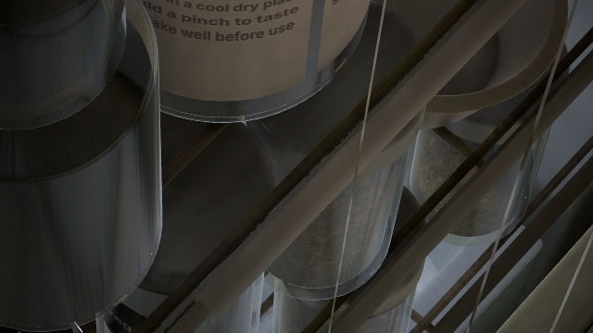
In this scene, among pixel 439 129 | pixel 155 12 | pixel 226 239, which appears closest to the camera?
pixel 155 12

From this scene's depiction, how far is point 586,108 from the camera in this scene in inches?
47.63

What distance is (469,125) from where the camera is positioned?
2.192 feet

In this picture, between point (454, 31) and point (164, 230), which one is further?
point (164, 230)

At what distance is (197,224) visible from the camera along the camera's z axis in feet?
1.678

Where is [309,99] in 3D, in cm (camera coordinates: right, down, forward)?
(0.3, -1.5, 52.6)

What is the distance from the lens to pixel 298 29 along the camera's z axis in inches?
17.83

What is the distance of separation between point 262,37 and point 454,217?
175mm

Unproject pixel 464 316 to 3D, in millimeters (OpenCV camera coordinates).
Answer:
(54, 48, 742)

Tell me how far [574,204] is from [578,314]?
354 millimetres

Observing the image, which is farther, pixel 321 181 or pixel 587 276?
pixel 587 276

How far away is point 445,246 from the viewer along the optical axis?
119.3 centimetres

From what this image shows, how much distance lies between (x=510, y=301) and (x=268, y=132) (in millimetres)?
698

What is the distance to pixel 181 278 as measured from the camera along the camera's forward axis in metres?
0.508

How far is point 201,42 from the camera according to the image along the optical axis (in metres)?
0.450

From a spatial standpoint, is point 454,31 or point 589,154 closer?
point 454,31

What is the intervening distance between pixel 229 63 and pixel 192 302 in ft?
0.158

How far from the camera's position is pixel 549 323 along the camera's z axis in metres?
0.956

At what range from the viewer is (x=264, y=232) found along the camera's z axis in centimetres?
46.0

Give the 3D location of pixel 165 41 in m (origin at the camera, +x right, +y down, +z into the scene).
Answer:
(-0.026, -0.025, 0.454)

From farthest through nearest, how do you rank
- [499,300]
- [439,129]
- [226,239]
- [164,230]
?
[499,300] > [439,129] > [164,230] > [226,239]

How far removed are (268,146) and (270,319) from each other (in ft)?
2.454

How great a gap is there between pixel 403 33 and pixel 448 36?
0.057m
